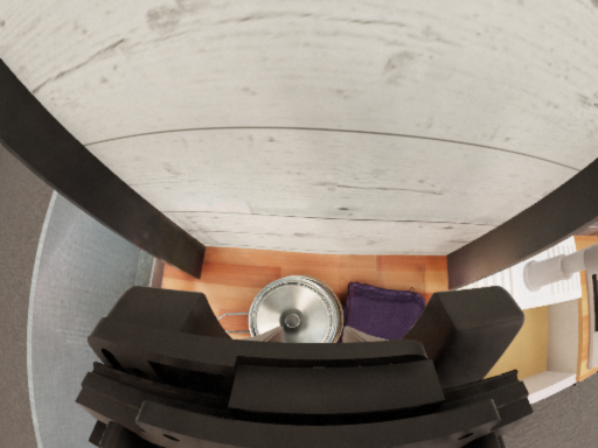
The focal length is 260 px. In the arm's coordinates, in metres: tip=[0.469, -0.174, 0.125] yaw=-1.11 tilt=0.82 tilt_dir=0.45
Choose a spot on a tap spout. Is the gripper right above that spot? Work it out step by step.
Tap spout: pixel (579, 263)
Going straight down, the gripper lands at: (311, 325)
Offset right in the picture ~ 0.336 m
Offset up in the picture ~ 0.034 m
Picture right, in the arm's axes = (cos(yaw), sin(yaw)) = (cos(-1.11), sin(-1.11)) = (0.445, -0.896)
Picture up, in the arm's axes = (-sin(yaw), cos(yaw)) = (0.896, 0.445)
Move = offset right * picture right + offset up * picture up = 0.336 * (0.445, -0.896) + 0.034 * (0.896, 0.445) = (0.180, -0.286) m
New position = tip + move = (0.469, -0.174) + (0.180, -0.286) = (0.649, -0.460) m
Distance to move = sqrt(0.180**2 + (-0.286)**2) = 0.338 m
Lined up (within 0.02 m)? 0.338 >= 0.02, so no
